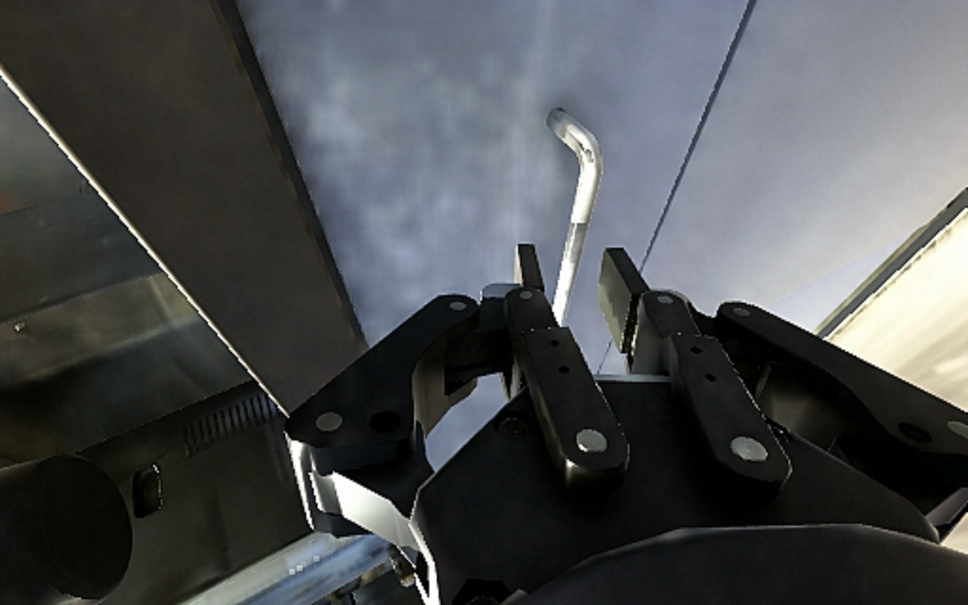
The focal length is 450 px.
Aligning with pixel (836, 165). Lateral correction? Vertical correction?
Right 20.6 centimeters, up 0.2 centimeters.

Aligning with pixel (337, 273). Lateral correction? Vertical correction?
Left 8.9 centimeters, down 0.6 centimeters.

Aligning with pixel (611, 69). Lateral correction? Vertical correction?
Right 1.3 centimeters, up 6.6 centimeters.

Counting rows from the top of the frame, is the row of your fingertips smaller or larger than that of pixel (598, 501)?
Smaller.

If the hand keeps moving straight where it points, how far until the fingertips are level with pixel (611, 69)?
About 2.1 centimeters.

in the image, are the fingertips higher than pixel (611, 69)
No.

